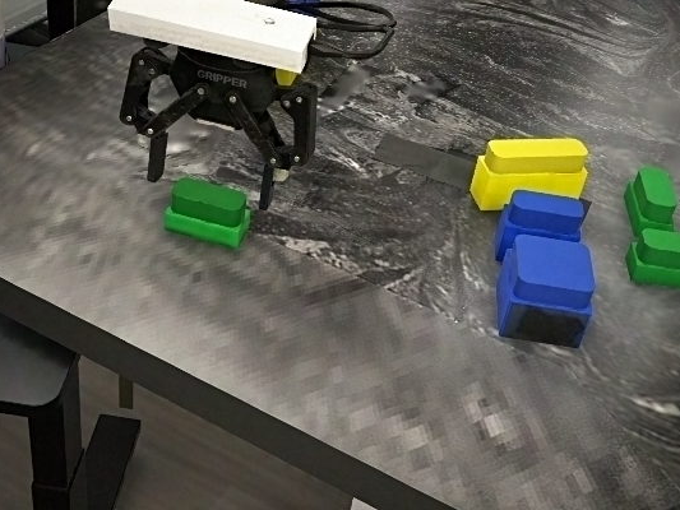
The photo places the green block at (230, 223) at a depth of 82.1cm.
The Euclidean distance from pixel (369, 109) to the blue square block at (539, 311) measures 33.8cm.
From the camera, pixel (577, 33) is more distant than pixel (504, 245) by 36.9cm.
The z-distance from the camera to pixel (369, 109) is 102.9cm.
Relative to the camera, the blue square block at (539, 311) sits at a depth of 77.4cm.
Of pixel (45, 231) and pixel (33, 344), the one sitting further away is pixel (33, 344).
Comparing pixel (620, 333) and pixel (229, 472), the more distant object is pixel (229, 472).
From the green block at (230, 223) to pixel (620, 333) it is 32.1cm.
